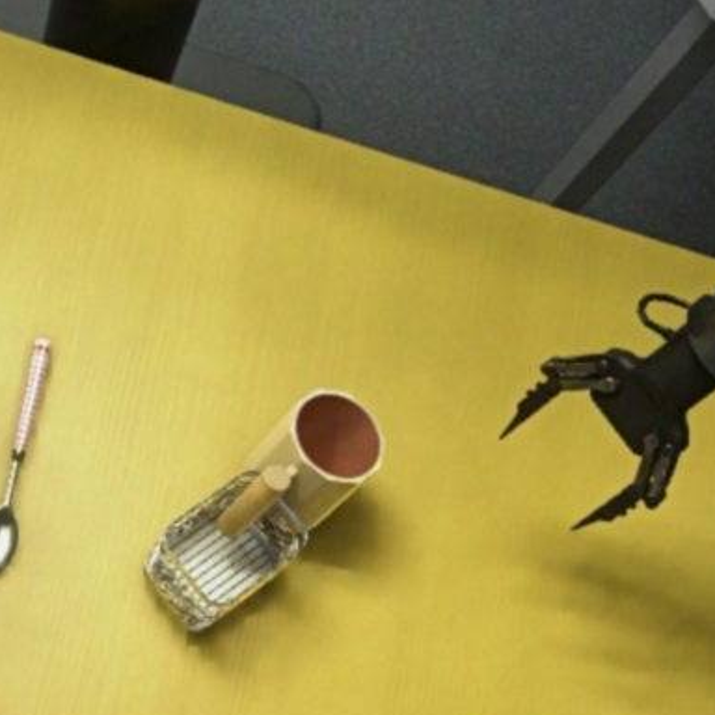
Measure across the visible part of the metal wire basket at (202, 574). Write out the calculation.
Real span ≈ 13.2 cm
Edge pixels: (159, 597), (286, 502)
Span in pixels = √((286 - 159)² + (597 - 502)²) = 159 px
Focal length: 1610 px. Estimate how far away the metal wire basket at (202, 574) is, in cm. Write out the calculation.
Depth = focal length · real span / span in pixels = 1610 · 13.2 / 159 = 133.7 cm
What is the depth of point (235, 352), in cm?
138.0
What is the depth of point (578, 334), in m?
1.492
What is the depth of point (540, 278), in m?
1.495
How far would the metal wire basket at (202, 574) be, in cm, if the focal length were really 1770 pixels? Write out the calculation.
Depth = focal length · real span / span in pixels = 1770 · 13.2 / 159 = 146.9 cm
